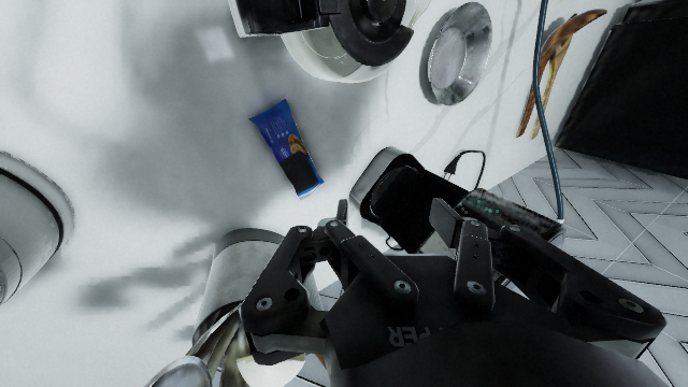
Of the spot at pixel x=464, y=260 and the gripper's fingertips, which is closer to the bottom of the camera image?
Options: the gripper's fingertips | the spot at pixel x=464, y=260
the spot at pixel x=464, y=260
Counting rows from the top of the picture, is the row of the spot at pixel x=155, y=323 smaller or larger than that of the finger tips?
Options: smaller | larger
larger
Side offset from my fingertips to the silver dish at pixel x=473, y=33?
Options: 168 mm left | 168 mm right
168 mm right
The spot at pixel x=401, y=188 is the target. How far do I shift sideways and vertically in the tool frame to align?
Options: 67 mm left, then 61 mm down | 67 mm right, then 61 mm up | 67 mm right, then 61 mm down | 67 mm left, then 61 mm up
67 mm right, then 61 mm down
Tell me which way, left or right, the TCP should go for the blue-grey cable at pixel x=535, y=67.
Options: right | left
right
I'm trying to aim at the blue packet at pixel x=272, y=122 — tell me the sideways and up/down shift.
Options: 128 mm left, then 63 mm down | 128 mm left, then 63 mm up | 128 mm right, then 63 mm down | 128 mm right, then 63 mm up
128 mm left, then 63 mm up
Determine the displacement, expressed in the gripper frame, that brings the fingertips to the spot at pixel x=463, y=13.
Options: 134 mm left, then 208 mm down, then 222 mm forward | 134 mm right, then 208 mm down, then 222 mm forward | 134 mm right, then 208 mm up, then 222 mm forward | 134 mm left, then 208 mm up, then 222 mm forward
134 mm right, then 208 mm up, then 222 mm forward
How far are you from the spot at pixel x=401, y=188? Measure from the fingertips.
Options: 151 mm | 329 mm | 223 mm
223 mm
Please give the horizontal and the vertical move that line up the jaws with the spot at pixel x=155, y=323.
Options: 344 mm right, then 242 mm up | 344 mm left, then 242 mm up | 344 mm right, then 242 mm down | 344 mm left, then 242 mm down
344 mm left, then 242 mm down
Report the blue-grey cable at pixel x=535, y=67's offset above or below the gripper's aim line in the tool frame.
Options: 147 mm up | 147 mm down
147 mm up
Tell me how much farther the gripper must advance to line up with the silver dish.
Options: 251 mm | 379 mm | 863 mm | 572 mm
251 mm
